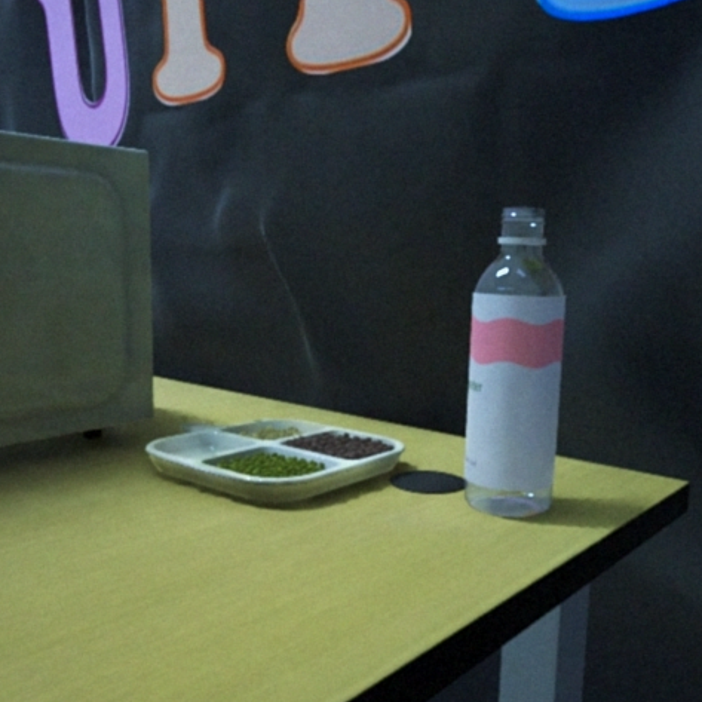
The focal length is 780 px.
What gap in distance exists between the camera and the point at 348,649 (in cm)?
33.6

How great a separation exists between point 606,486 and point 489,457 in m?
0.141

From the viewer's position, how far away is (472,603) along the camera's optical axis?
38.3cm

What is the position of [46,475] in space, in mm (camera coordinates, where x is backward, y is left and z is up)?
(-593, 229, -94)

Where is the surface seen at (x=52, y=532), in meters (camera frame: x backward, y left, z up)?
(-0.474, 0.179, -0.109)

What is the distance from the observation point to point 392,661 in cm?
32.6

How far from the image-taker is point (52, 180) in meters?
0.612

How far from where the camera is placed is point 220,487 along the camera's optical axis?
0.552 metres

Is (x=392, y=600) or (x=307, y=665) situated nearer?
(x=307, y=665)

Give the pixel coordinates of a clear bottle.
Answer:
(524,294)

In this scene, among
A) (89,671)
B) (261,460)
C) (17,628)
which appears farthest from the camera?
(261,460)

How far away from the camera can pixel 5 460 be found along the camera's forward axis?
0.633 meters

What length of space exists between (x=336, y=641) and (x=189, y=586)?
0.095 metres

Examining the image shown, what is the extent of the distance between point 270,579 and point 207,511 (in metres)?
0.122

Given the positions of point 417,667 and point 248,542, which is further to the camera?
point 248,542

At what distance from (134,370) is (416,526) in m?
0.317

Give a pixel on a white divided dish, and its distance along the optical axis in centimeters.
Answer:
(223, 441), 65.3 centimeters

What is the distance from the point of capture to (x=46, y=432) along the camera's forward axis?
0.632 m

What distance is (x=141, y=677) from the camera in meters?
0.311
